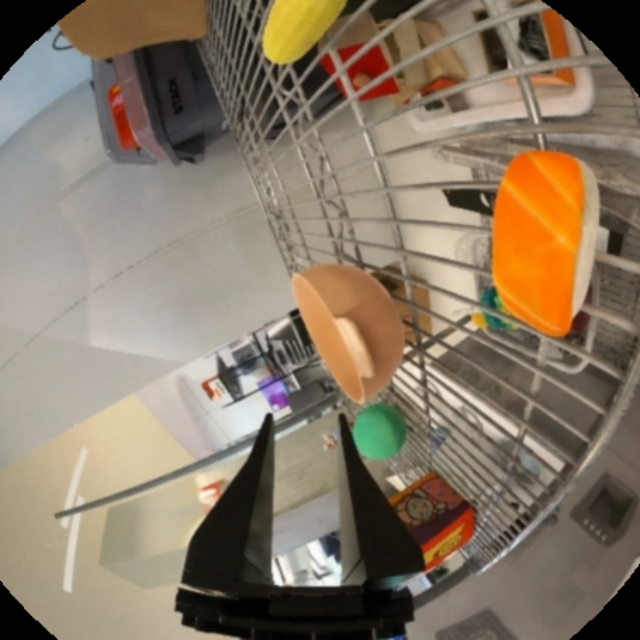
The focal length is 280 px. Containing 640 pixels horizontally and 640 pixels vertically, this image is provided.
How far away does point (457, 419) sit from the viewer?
677 millimetres

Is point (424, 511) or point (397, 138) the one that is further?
point (397, 138)

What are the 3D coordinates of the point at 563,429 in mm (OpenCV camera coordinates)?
(538, 233, 406)

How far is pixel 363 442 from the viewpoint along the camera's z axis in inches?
10.98

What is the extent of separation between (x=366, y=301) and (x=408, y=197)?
3.816 feet

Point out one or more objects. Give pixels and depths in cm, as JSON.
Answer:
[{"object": "orange sushi toy", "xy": [563, 201], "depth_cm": 4.3}]

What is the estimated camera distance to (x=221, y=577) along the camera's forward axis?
5.6cm

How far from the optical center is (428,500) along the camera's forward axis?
235mm

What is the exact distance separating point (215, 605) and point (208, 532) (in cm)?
2.8

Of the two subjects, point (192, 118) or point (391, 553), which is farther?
point (192, 118)

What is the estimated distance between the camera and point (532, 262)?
0.181ft

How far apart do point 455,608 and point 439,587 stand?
2.81 inches

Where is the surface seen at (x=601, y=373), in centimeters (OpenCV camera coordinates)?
(74.7, 13.0, 45.0)

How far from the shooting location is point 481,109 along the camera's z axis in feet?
1.131

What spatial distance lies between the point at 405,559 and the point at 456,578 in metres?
0.377

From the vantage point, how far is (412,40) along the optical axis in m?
0.269

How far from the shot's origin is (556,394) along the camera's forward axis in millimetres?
486

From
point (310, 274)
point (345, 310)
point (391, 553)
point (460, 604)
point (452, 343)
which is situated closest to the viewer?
point (391, 553)
